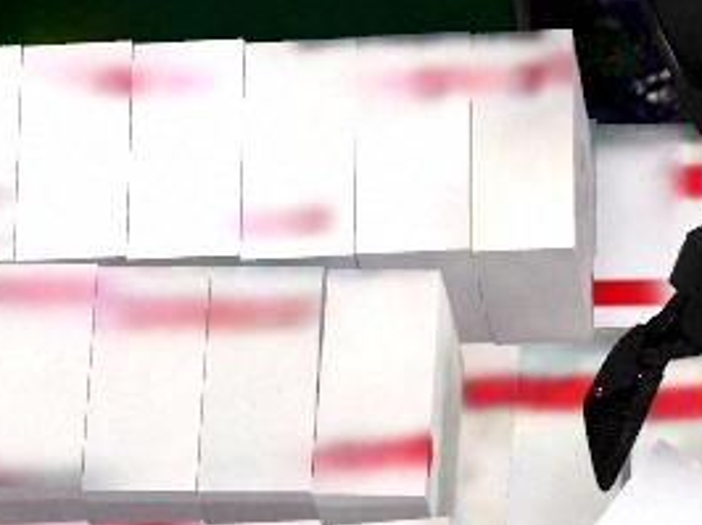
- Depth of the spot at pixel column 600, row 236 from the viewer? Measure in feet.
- Maybe 8.7 feet.
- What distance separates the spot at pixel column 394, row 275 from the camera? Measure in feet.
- The camera is 8.2 feet from the spot at pixel column 394, row 275.
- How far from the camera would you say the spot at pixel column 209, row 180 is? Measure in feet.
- The spot at pixel column 209, row 180 sits about 8.4 feet away.
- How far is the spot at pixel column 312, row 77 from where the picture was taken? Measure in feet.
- I'd say 8.4 feet.
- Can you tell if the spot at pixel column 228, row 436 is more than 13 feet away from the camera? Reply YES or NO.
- NO
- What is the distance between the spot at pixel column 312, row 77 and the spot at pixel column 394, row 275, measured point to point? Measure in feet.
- They're about 0.4 feet apart.
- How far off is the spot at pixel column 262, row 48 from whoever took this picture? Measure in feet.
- Looks like 8.5 feet.
